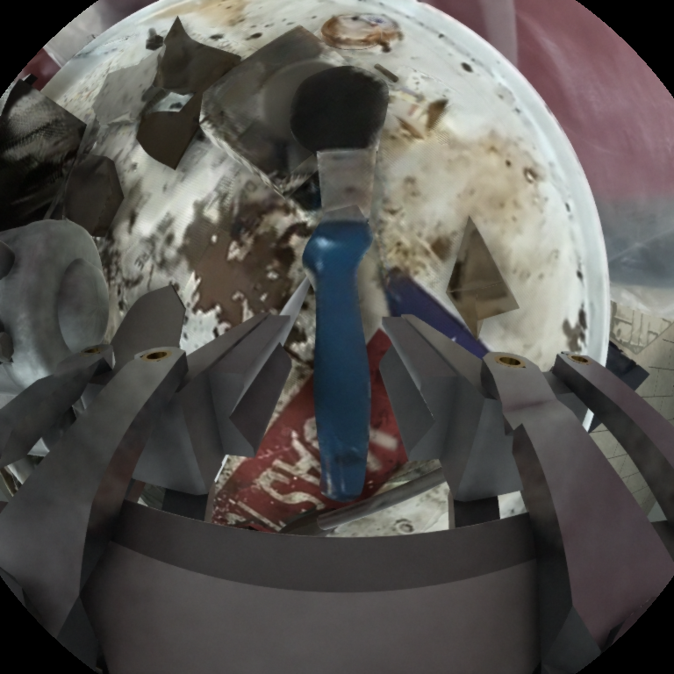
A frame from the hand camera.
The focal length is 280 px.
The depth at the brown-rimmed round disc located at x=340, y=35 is 10.3 cm.
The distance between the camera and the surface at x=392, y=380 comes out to 8.9 cm.
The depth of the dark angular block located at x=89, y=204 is 11.0 cm.
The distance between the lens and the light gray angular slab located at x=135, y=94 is 10.8 cm.
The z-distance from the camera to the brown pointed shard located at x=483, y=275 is 10.9 cm.
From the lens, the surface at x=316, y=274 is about 10.5 cm away.
